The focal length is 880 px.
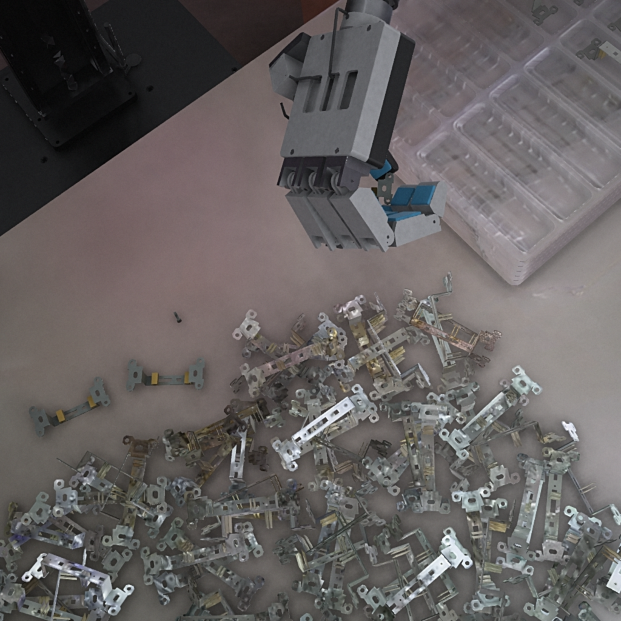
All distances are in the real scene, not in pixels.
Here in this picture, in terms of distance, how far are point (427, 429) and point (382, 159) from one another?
25.9 cm

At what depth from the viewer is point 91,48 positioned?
4.632 ft

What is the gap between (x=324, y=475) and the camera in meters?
0.850

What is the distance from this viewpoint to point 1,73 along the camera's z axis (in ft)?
5.126

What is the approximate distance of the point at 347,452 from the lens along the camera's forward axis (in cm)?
83.1

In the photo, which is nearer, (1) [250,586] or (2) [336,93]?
(2) [336,93]

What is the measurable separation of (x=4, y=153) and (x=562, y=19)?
95.4 cm

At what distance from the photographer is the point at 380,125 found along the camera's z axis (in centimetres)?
72.2

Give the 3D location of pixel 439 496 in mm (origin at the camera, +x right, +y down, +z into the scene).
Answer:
(116, 167, 793)

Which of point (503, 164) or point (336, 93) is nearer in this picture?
point (336, 93)

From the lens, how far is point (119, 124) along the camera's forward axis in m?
1.497

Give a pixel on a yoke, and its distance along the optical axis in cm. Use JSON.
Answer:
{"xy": [352, 455], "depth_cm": 83.2}

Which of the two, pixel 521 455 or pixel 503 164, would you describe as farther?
pixel 503 164

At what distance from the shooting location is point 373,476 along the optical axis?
0.826m

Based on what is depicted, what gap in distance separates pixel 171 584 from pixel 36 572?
13.3 cm

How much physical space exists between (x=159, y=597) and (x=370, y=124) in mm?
459

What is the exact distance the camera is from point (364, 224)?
73.4cm

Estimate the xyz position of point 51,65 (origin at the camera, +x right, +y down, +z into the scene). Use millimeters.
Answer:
(-421, -399, 1433)
